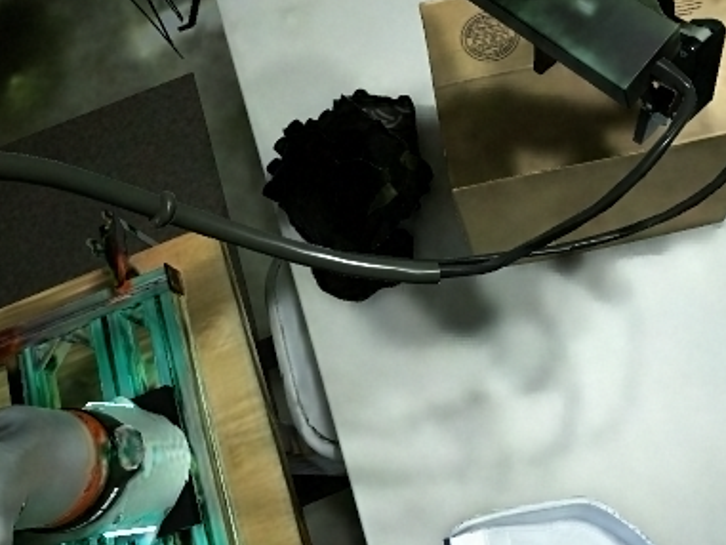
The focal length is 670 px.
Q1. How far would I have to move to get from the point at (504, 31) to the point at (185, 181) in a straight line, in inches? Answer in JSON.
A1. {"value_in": 57.7}

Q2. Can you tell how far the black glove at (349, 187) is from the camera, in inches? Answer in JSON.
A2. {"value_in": 28.4}

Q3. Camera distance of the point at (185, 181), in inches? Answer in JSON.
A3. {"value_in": 75.1}

